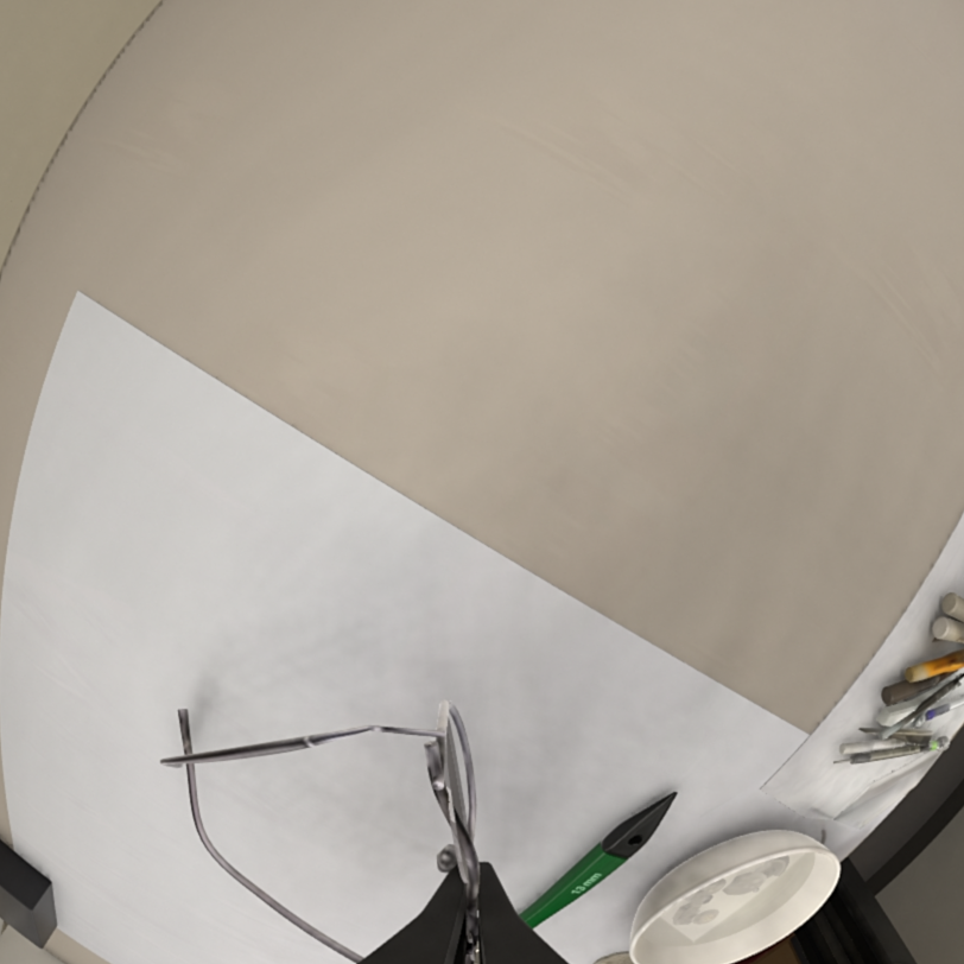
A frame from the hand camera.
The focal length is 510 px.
Question: Tell me the gap between the fingertips and the white dish seen at [686, 927]. [mm] Tell me briefly.
Answer: approx 157 mm

Question: Along the approach direction, how far is the black rectangular box seen at [26, 871] past the fingertips in mm? Tell me briefly.
Answer: Approximately 63 mm.

Question: For the black rectangular box seen at [26, 871], what's the left/right correction for the gripper in mm? Tell me briefly.
Answer: For the black rectangular box seen at [26, 871]: 322 mm to the left.

